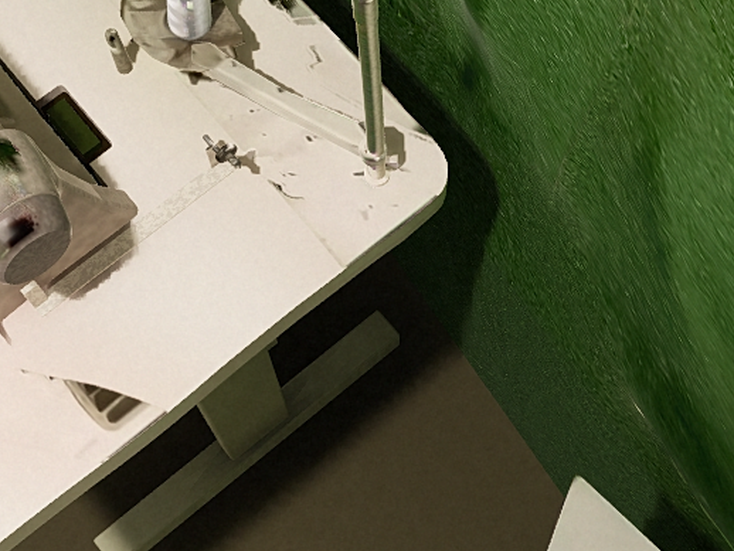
The Euclidean distance from the sewing machine handwheel seen at column 16, row 231 to the thread stand seen at column 149, row 2 measures 1 ft.
Given the thread stand seen at column 149, row 2 and the sewing machine handwheel seen at column 16, row 231, the farther one from the lens is the thread stand.
Comparing the spot at pixel column 258, row 98 and the spot at pixel column 610, row 455, the more distant object is the spot at pixel column 610, row 455.
Measured from the camera, the spot at pixel column 570, row 374 is 5 ft away.
Out of the spot at pixel column 194, row 63 and the spot at pixel column 522, row 344, closest to the camera is the spot at pixel column 194, row 63.
